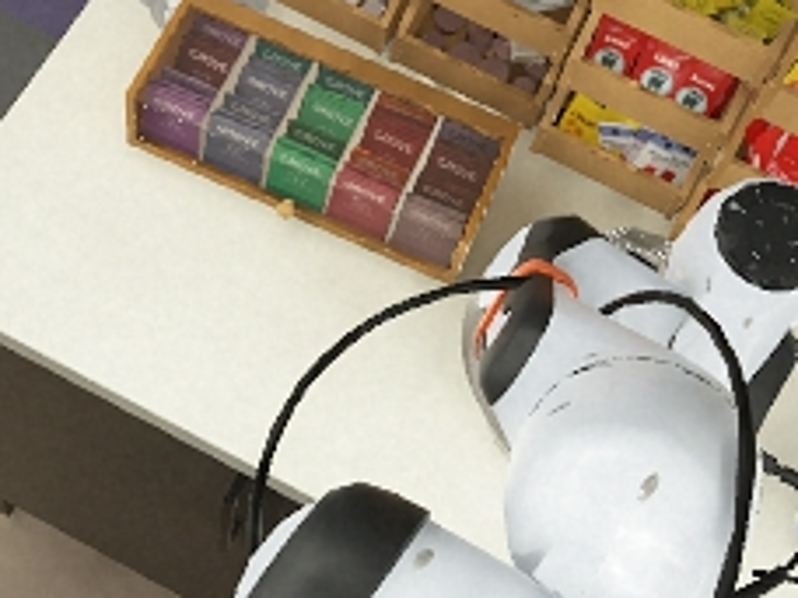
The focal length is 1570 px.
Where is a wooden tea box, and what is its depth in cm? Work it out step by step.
Position in the image: (355, 180)
Opposite edges: (144, 60), (486, 207)
Size in the image = √((486 - 144)² + (207 - 60)²) = 372 px
Physical size ≈ 34.6 cm
Distance from the camera = focal length × physical size / size in the image = 1570 × 34.6 / 372 = 146.0 cm
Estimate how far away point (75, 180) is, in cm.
150.4
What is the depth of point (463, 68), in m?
1.555
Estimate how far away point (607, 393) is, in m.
0.650
